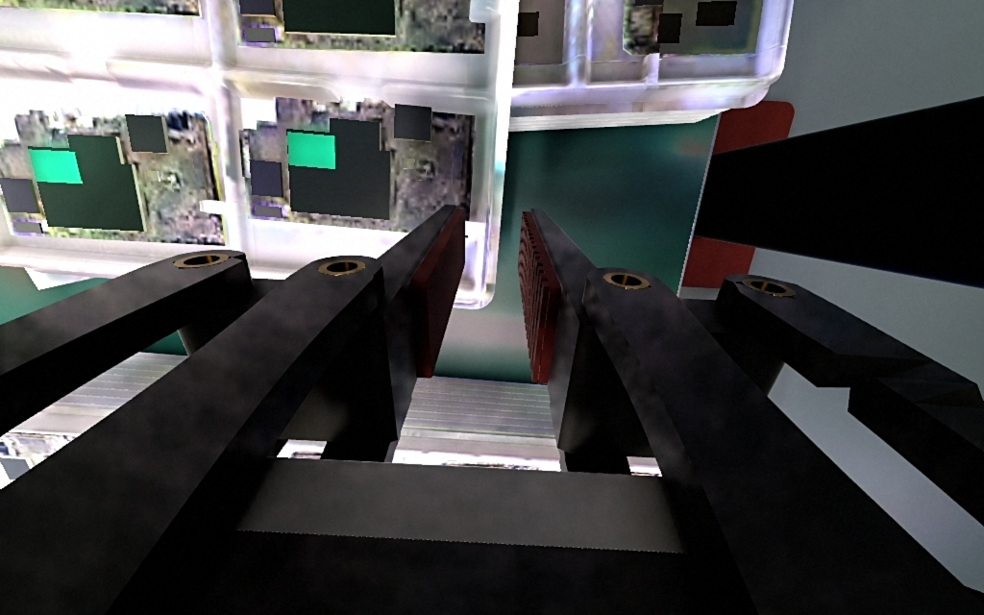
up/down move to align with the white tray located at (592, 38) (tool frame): Up by 7 centimeters
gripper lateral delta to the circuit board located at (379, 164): Left by 5 centimeters
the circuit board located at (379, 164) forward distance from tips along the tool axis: 3 centimeters
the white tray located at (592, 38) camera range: 14 centimeters
